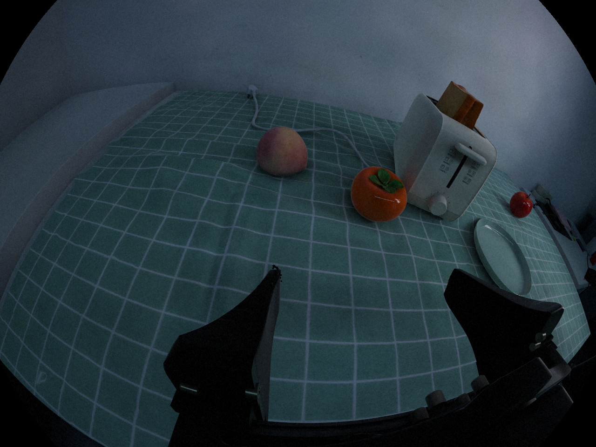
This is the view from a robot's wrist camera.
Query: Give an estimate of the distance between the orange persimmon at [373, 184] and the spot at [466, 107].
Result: About 20.1cm apart.
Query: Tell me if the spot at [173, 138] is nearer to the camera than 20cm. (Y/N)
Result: N
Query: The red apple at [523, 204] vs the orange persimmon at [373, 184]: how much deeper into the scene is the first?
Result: Close to 12.4cm.
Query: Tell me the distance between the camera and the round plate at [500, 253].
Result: Roughly 31.8cm.
